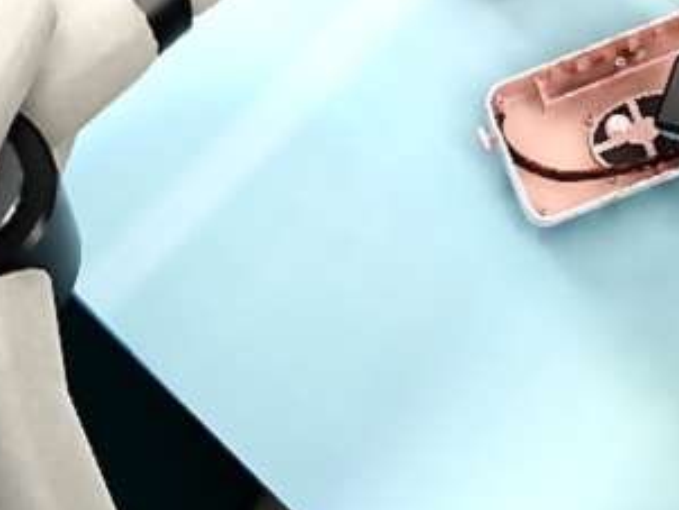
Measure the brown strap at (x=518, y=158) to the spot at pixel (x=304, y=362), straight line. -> 0.18 m
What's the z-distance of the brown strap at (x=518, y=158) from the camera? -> It's about 1.31 m away.
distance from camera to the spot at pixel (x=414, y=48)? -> I'd say 1.35 m.
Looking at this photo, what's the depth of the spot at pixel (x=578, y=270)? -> The spot at pixel (x=578, y=270) sits about 1.33 m away.
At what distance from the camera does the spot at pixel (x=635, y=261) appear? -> I'd say 1.33 m.
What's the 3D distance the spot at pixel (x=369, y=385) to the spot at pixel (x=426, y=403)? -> Looks like 0.04 m.
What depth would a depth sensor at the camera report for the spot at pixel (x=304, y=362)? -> Maybe 1.33 m.
